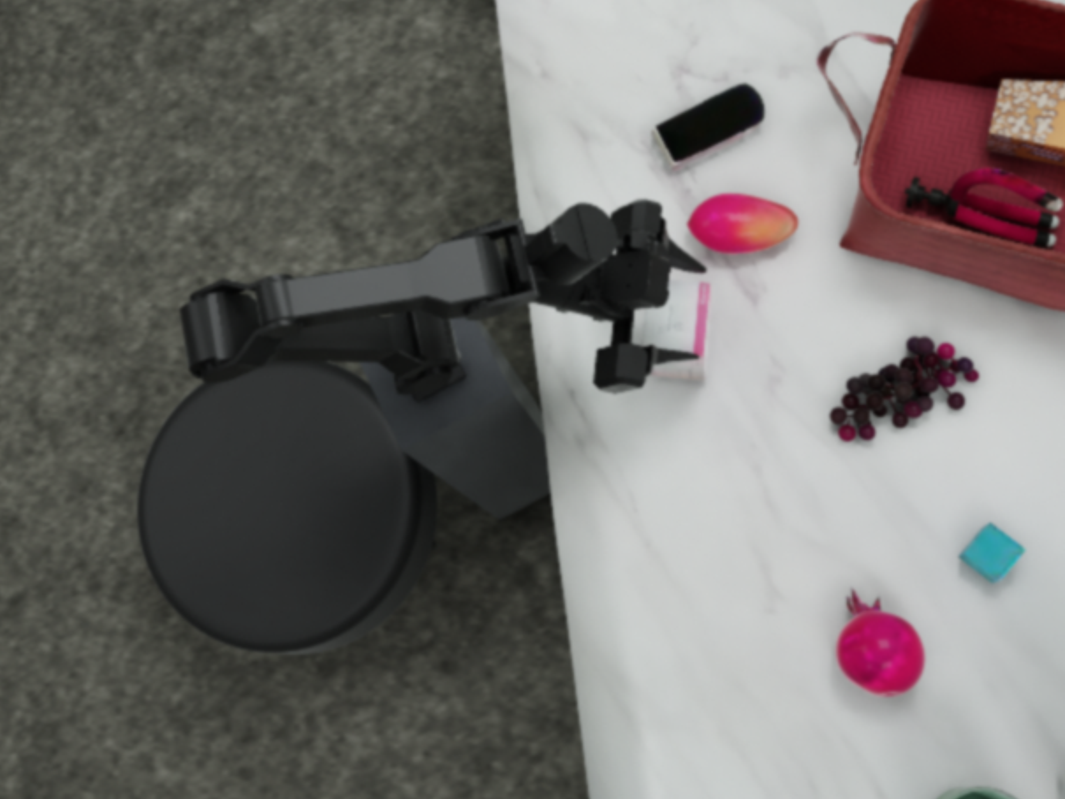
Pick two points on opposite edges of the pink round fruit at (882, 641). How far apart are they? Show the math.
True span ≈ 7.8 cm
Endpoints: (867, 691), (891, 614)
Apparent span = √((891 − 867)² + (691 − 614)²) = 81 px
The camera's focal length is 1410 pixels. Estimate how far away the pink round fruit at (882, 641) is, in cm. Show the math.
Distance = focal length × true span ÷ apparent span = 1410 × 7.8 ÷ 81 = 135.8 cm
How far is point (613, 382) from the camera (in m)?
1.346
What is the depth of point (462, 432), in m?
1.633
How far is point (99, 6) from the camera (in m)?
2.686
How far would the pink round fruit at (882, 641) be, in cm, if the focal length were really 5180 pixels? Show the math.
Distance = focal length × true span ÷ apparent span = 5180 × 7.8 ÷ 81 = 498.8 cm
